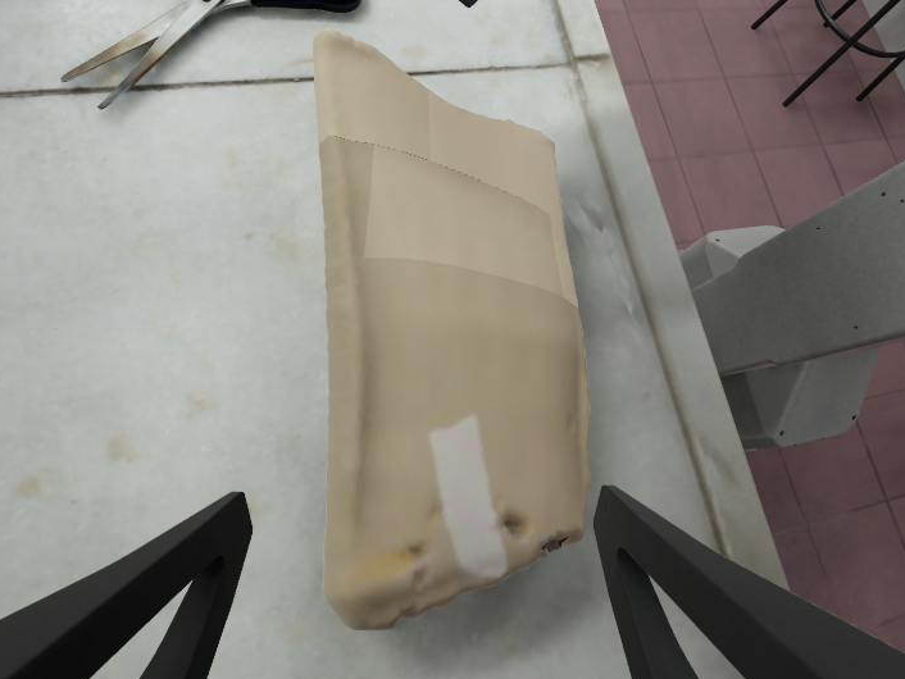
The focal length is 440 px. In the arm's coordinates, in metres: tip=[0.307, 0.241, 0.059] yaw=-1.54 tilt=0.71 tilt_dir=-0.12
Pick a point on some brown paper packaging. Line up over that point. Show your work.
Brown paper packaging: at (512, 481)
Going straight down, the gripper lands at: (411, 495)
Gap right in the image ≈ 0.038 m
Gap up in the image ≈ 0.005 m
Image right, in the arm's axes = (cos(yaw), sin(yaw)) = (cos(-1.54), sin(-1.54)) = (0.031, -1.000)
Image up, in the arm's axes = (-sin(yaw), cos(yaw)) = (1.000, 0.031)
Move = gap right × image right + gap up × image up = 0.038 × (0.031, -1.000) + 0.005 × (1.000, 0.031) = (0.006, -0.038) m
New position = tip + move = (0.307, 0.241) + (0.006, -0.038) = (0.313, 0.203) m
Distance to move = √(0.006² + (-0.038)²) = 0.038 m
Lined up before the move (within 0.02 m)? 0.038 ≥ 0.02, so no
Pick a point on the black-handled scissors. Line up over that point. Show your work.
Black-handled scissors: at (173, 19)
Going straight down, the gripper lands at: (411, 495)
Gap right in the image ≈ -0.141 m
Gap up in the image ≈ 0.261 m
Image right, in the arm's axes = (cos(yaw), sin(yaw)) = (cos(-1.54), sin(-1.54)) = (0.031, -1.000)
Image up, in the arm's axes = (-sin(yaw), cos(yaw)) = (1.000, 0.031)
Move = gap right × image right + gap up × image up = -0.141 × (0.031, -1.000) + 0.261 × (1.000, 0.031) = (0.257, 0.149) m
New position = tip + move = (0.307, 0.241) + (0.257, 0.149) = (0.564, 0.390) m
Distance to move = √(0.257² + 0.149²) = 0.297 m
Lined up before the move (within 0.02 m)? 0.297 ≥ 0.02, so no
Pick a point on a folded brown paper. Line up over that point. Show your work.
Folded brown paper: at (383, 117)
Going straight down, the gripper lands at: (411, 495)
Gap right in the image ≈ -0.016 m
Gap up in the image ≈ 0.143 m
Image right, in the arm's axes = (cos(yaw), sin(yaw)) = (cos(-1.54), sin(-1.54)) = (0.031, -1.000)
Image up, in the arm's axes = (-sin(yaw), cos(yaw)) = (1.000, 0.031)
Move = gap right × image right + gap up × image up = -0.016 × (0.031, -1.000) + 0.143 × (1.000, 0.031) = (0.143, 0.020) m
New position = tip + move = (0.307, 0.241) + (0.143, 0.020) = (0.450, 0.261) m
Distance to move = √(0.143² + 0.020²) = 0.144 m
Lined up before the move (within 0.02 m)? 0.144 ≥ 0.02, so no
